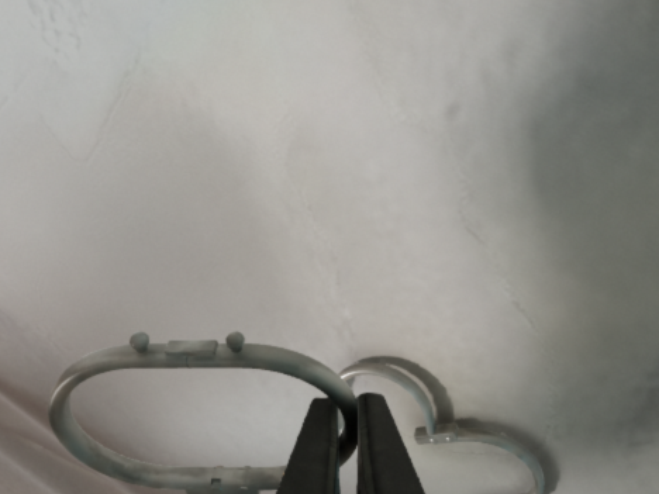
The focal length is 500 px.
real distance the point at x=380, y=75 to the point at x=14, y=131	5.3 in.
dist the point at x=373, y=186 to the point at x=428, y=142	0.8 in.
the point at x=306, y=116 / the point at x=337, y=324 distance	3.0 in.
the point at x=135, y=204 depth beyond the point at x=380, y=75	1.8 in.
